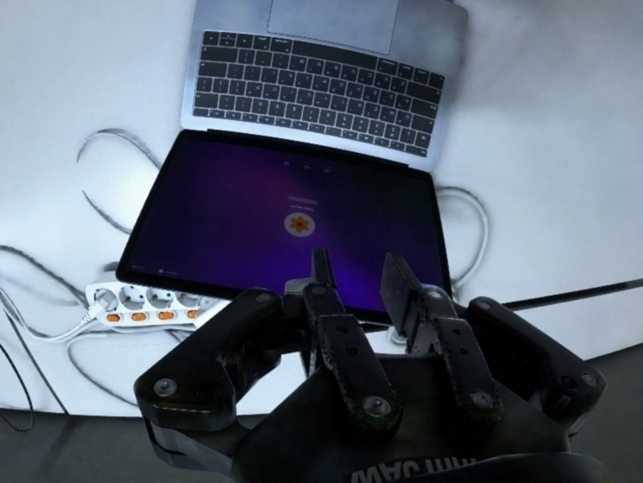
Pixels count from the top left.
Getting the TCP in line with the white plug at (105,304) takes 0.273 m to the left and 0.159 m down.
The horizontal offset in the image from the tool tip to the surface at (393,89) is 0.083 m to the right.
To bring the jaws onto the surface at (493,58) vertically in the wrist view, the gripper should travel 0.159 m up.
To touch the surface at (188,134), the robot must shift its gripper 0.148 m to the left, 0.044 m up and 0.271 m forward.
Counting only the direction the gripper points, the white plug at (105,304) is ahead of the jaw tips by 0.224 m.
According to the wrist camera, the surface at (393,89) sits relative to the claw's center line at 0.098 m up.
With the gripper as reference, the surface at (493,58) sits to the right.
